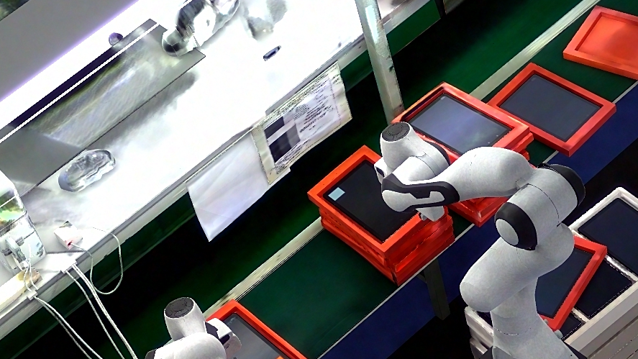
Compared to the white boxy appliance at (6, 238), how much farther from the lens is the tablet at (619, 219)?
That's about 2.3 feet.
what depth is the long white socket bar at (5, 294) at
The depth is 13.4 feet.
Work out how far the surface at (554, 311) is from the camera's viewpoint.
15.0 feet, roughly.
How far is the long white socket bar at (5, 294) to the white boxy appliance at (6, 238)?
0.4 feet or so.
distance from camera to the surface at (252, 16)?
It's 15.1 feet away.
